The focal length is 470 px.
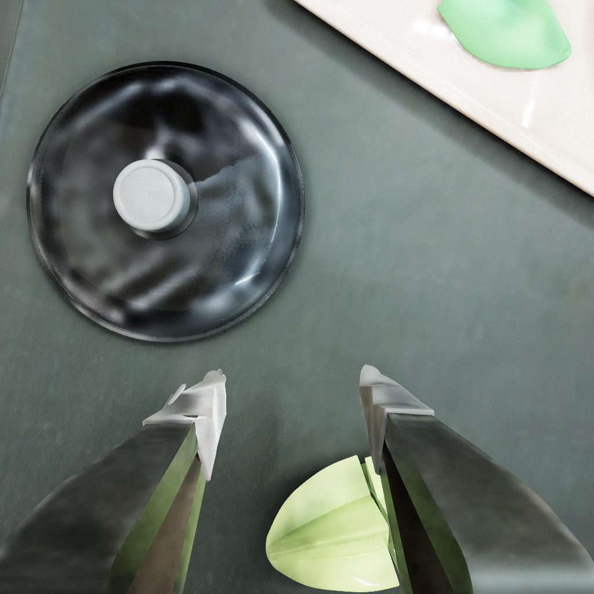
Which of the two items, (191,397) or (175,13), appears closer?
(191,397)

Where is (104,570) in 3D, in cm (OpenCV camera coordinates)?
(-2.9, 4.1, 7.1)

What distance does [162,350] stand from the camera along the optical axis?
0.205 meters

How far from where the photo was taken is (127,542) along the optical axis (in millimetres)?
76

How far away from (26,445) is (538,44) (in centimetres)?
27.4

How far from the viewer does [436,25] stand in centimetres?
19.4

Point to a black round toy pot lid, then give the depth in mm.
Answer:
(171,158), 185 mm

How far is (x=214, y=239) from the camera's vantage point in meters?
0.187

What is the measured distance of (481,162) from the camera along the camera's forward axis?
0.657ft

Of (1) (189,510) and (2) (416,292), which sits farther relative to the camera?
(2) (416,292)

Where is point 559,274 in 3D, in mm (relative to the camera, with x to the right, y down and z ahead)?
(114, -10, 203)

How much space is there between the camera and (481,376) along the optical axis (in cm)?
20.6

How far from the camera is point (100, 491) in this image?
88mm

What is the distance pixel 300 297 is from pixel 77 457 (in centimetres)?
12.2

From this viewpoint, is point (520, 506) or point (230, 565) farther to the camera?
point (230, 565)

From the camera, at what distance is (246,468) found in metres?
0.208

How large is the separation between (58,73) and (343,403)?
186 millimetres
